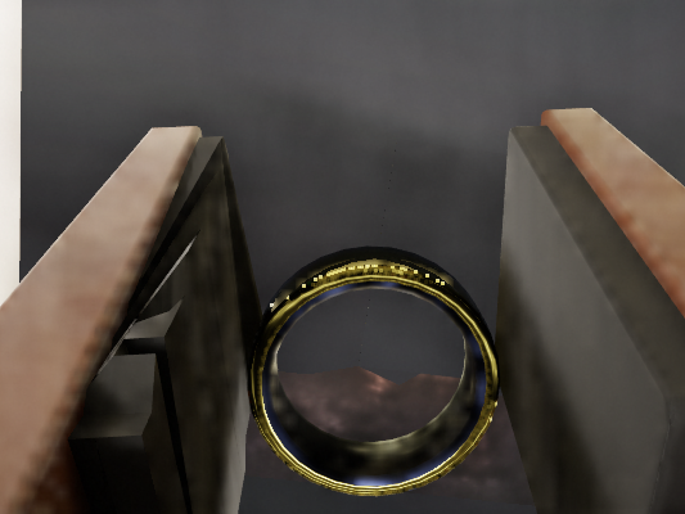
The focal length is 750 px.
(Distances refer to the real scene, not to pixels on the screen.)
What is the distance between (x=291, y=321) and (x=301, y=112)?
3.4 centimetres

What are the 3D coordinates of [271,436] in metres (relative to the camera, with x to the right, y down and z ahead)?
(-0.007, 0.017, 0.070)

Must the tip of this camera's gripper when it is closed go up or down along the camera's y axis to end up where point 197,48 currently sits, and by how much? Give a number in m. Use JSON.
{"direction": "up", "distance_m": 0.025}

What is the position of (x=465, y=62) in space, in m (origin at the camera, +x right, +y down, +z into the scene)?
(0.015, -0.024, 0.090)

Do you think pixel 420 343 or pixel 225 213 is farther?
pixel 420 343

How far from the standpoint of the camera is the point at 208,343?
0.050m

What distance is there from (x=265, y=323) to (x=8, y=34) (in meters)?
0.051

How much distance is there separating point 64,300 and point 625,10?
7.6cm

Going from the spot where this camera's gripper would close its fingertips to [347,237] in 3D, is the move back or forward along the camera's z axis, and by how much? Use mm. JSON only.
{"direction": "forward", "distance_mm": 28}

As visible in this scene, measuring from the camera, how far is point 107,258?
0.043 meters

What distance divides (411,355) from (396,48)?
41 mm

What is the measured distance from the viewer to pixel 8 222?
3.80 inches

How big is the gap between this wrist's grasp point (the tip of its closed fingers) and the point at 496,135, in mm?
33

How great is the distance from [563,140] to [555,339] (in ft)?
0.053

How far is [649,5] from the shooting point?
89mm

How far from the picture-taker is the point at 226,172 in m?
0.062

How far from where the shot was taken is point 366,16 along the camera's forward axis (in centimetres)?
8.8

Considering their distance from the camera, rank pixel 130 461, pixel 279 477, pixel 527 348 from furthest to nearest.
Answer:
1. pixel 279 477
2. pixel 527 348
3. pixel 130 461

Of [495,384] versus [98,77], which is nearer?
[495,384]

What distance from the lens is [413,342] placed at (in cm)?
10.3

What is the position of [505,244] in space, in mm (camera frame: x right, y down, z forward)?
(14, -1, 66)

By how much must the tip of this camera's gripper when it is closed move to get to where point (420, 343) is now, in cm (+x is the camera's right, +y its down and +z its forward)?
(0.8, 1.2, 3.4)

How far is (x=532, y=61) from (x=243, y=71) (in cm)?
3.5

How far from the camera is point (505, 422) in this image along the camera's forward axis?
107mm

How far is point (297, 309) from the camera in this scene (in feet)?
0.218

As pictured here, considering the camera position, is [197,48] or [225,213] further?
[197,48]

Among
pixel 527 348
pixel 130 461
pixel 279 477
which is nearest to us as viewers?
pixel 130 461
